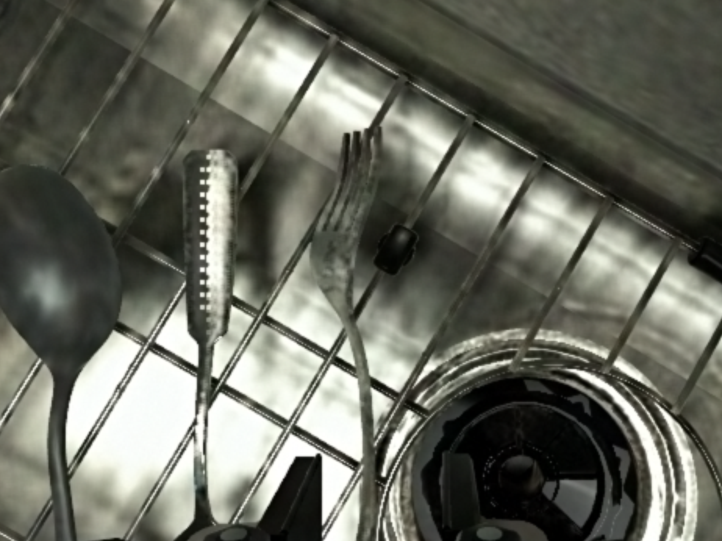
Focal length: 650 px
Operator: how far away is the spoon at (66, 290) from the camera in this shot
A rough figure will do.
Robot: 9 inches.
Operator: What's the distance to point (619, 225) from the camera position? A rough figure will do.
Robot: 9 inches.
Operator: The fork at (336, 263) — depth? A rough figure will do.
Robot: 8 inches.
